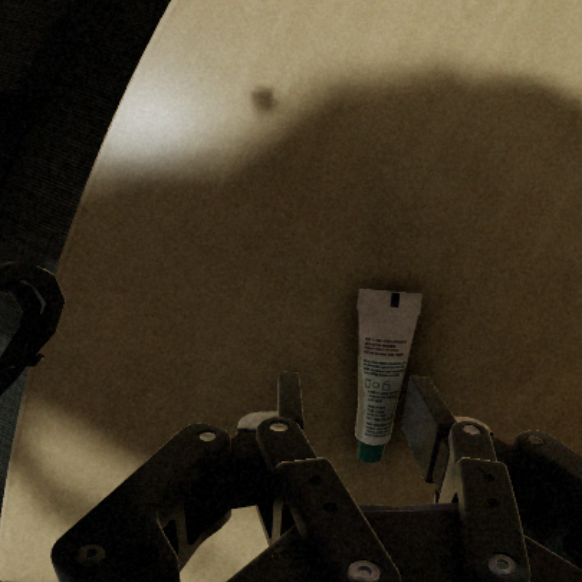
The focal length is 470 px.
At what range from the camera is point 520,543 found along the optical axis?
0.071 meters

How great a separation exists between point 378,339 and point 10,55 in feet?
3.554

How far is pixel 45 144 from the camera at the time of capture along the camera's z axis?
0.890 metres

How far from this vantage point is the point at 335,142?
0.164 meters

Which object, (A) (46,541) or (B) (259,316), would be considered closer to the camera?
(B) (259,316)

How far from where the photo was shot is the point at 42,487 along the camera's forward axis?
0.201 metres

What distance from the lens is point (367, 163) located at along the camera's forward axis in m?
0.166

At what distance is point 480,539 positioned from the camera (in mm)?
73

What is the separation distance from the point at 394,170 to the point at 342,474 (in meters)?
0.128

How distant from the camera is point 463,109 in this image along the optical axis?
160mm

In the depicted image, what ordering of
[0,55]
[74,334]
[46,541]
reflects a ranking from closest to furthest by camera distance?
[74,334] < [46,541] < [0,55]

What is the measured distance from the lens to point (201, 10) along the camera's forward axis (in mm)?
153

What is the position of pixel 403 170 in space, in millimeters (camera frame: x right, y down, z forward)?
(40, -44, 166)

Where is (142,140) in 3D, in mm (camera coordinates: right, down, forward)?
(-54, -57, 164)

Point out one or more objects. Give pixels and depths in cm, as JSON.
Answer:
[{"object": "small white tube", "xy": [377, 370], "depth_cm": 17.1}]

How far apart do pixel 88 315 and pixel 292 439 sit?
0.110 meters

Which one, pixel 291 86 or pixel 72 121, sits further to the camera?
pixel 72 121
